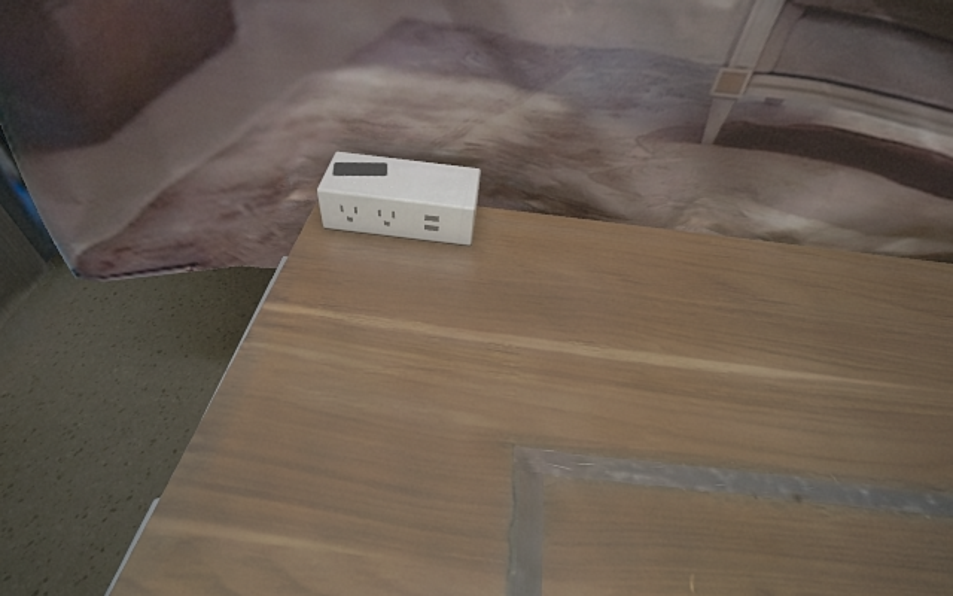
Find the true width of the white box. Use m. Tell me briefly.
Approximately 0.075 m.
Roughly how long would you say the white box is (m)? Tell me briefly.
My estimate is 0.140 m.
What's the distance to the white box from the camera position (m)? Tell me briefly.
Close to 0.449 m.
